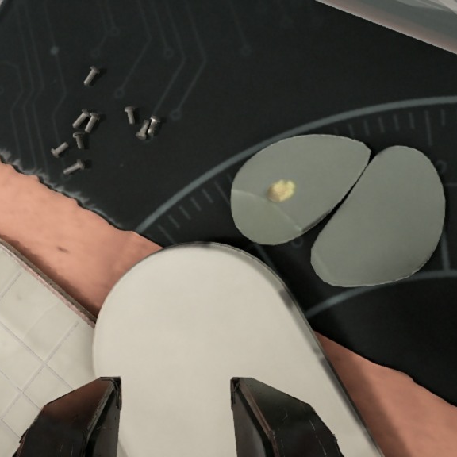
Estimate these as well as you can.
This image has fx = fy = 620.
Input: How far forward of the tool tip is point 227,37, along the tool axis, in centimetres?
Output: Around 12.6 centimetres
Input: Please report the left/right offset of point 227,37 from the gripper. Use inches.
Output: 0.7 inches right
